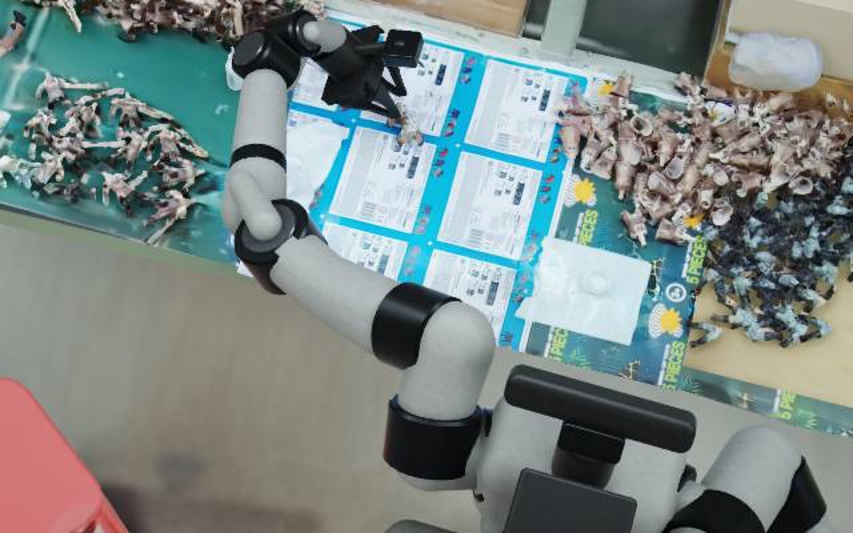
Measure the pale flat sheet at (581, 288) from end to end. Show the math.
True span ≈ 12.9 cm
Edges: (541, 278), (642, 304)
Apparent span = √((642 − 541)² + (304 − 278)²) = 104 px
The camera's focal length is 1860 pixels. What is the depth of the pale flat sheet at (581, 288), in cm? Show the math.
Depth = focal length × true span / apparent span = 1860 × 12.9 / 104 = 230.7 cm
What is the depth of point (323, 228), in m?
2.339
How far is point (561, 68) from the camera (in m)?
2.457
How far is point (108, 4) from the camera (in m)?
2.457
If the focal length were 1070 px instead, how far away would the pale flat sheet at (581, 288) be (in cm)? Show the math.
Depth = focal length × true span / apparent span = 1070 × 12.9 / 104 = 132.7 cm
